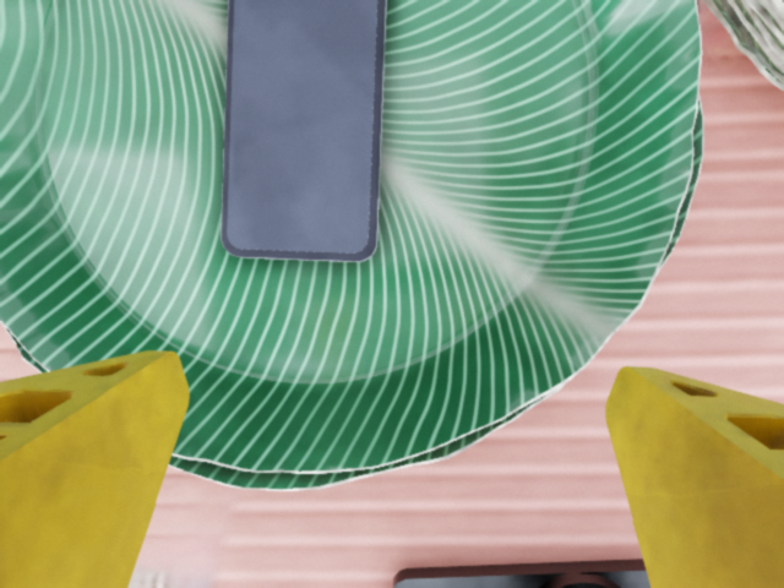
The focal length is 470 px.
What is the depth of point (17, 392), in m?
0.07
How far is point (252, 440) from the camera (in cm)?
20.0
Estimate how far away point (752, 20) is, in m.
0.22
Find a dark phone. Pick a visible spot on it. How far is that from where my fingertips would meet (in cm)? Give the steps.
Where the fingertips would meet: at (396, 380), depth: about 9.7 cm
Dark phone: at (304, 123), depth: about 20.7 cm
Forward = object depth - fingertip depth = 20.7 - 9.7 = 11.0 cm
Right of the fingertips: about -3.9 cm
Down from the fingertips: about -9.3 cm
Total distance = sqrt(forward^2 + right^2 + down^2) = sqrt(11.0^2 + (-3.9)^2 + (-9.3)^2) = 14.9 cm
